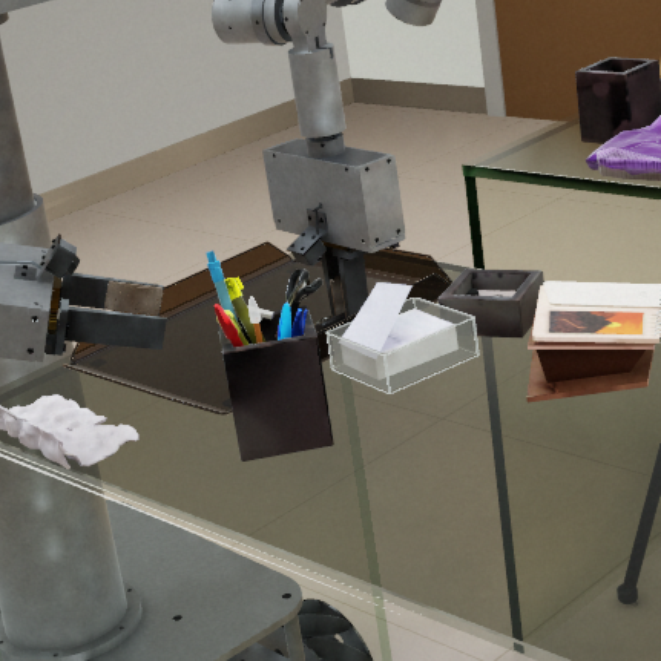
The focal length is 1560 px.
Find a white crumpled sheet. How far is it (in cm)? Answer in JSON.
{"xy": [71, 439], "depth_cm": 139.8}
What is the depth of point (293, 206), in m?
1.519
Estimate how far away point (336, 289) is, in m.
1.531
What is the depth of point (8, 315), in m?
1.183
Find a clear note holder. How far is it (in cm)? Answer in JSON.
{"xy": [431, 362], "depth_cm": 141.5}
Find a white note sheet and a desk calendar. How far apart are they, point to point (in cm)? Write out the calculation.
White note sheet: at (376, 319), depth ≈ 143.1 cm
Desk calendar: at (614, 332), depth ≈ 133.3 cm
Gap across the image ≈ 19.6 cm
Depth gap = 143.1 − 133.3 = 9.8 cm
Total distance = √(gap across the image² + depth gap²) = √(19.6² + 9.8²) = 21.9 cm
